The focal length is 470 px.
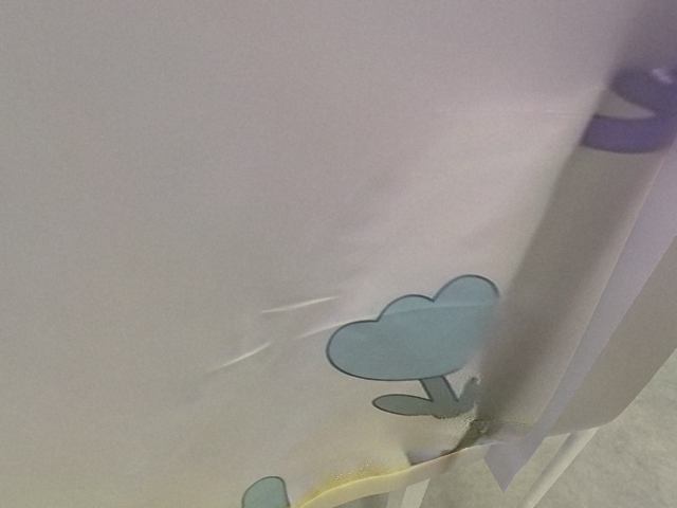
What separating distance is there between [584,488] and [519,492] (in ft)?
0.577

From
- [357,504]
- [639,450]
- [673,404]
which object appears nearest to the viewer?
[357,504]

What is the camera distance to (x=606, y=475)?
4.152ft

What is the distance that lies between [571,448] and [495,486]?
2.507ft

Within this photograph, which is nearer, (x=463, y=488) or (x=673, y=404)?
(x=463, y=488)

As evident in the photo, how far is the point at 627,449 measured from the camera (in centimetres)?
132.1

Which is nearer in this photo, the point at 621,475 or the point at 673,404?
the point at 621,475

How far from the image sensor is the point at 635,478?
1.261m

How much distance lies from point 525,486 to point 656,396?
1.828ft

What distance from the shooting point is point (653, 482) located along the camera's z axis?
1.256m

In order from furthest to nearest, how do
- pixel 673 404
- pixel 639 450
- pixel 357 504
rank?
pixel 673 404
pixel 639 450
pixel 357 504

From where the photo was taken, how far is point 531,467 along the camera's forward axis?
1.278 m

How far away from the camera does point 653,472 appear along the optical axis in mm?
1274

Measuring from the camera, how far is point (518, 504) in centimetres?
73.6

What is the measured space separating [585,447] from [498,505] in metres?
0.325

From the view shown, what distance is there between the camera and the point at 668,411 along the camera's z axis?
1410 millimetres

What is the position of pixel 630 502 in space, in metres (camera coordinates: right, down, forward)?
(0.761, 0.646, 1.217)

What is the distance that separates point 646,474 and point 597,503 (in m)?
0.182

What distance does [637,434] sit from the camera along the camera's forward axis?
135.4 cm

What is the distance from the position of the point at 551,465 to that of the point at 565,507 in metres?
0.744

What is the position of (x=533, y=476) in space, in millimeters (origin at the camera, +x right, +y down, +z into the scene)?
(526, 600, 1260)

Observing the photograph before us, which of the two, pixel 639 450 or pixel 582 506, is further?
pixel 639 450

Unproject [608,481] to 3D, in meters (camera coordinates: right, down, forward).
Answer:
(0.726, 0.609, 1.256)
